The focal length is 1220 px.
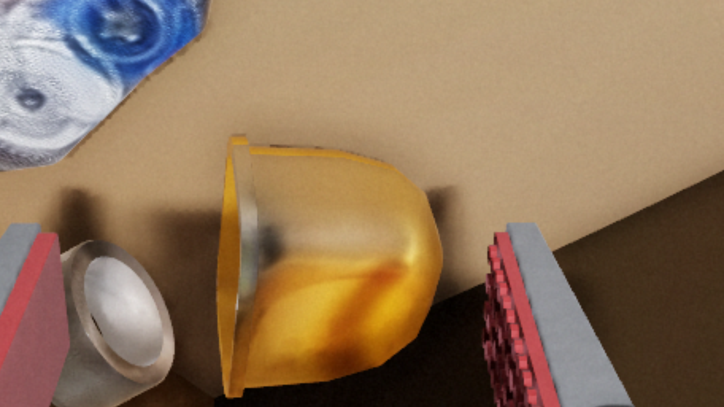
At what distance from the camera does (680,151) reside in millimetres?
289

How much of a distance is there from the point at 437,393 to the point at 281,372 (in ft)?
0.150

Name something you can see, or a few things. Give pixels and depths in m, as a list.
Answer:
- orange container (305, 242): 0.259 m

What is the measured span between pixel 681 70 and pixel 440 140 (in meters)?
0.056

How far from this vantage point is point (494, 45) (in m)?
0.265

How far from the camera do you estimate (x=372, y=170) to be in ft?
0.901

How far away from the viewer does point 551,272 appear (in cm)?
17.8

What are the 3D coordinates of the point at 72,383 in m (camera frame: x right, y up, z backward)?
(-0.068, -0.042, -0.282)

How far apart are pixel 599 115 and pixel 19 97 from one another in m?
0.129

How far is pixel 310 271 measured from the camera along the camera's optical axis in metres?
0.261

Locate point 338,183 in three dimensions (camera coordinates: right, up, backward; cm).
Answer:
(-0.5, 0.4, -26.8)

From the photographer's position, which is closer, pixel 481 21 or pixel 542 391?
pixel 542 391

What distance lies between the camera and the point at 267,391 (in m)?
0.345

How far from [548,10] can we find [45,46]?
0.104m

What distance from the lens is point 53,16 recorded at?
224mm

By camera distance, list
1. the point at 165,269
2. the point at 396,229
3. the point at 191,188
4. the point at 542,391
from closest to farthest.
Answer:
the point at 542,391
the point at 396,229
the point at 191,188
the point at 165,269

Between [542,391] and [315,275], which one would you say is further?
[315,275]

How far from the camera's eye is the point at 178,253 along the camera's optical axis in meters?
0.310
